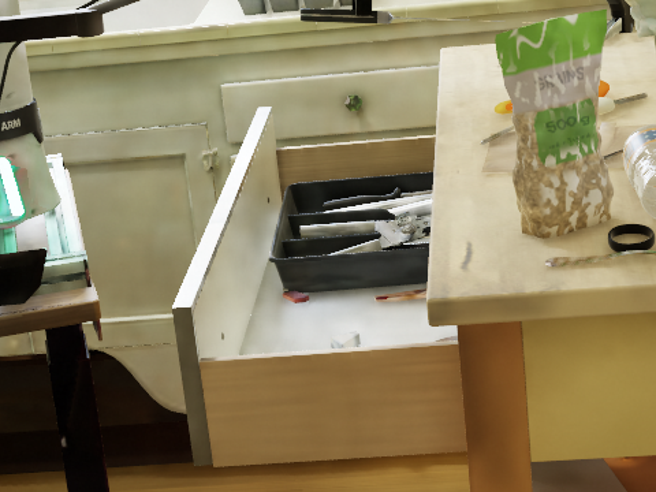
Query: What is the distance between the camera and the black band seen at (643, 231)?
Result: About 5.5 feet.
Query: Depth-wise, which is further back, the point at (554, 440) or the can opener seen at (398, 231)?
Result: The can opener seen at (398, 231).
Query: At what distance from the camera does the point at (172, 489) appear?
Result: About 10.7 feet.
Query: How far is the packet seen at (570, 135) from me, looking through this camera?
Result: About 5.6 feet.
Query: Distance of the can opener seen at (398, 231) relative to the packet seen at (570, 135)?
Result: About 1.9 feet.
Query: Now find how far the point at (336, 463) is from the point at (172, 489).
Result: About 1.0 feet.
Query: what's the real distance the point at (554, 440) to the black band seen at (643, 231)
Result: About 0.7 feet.
Query: Depth of the point at (336, 463) from the viewer?
Result: About 10.8 feet.
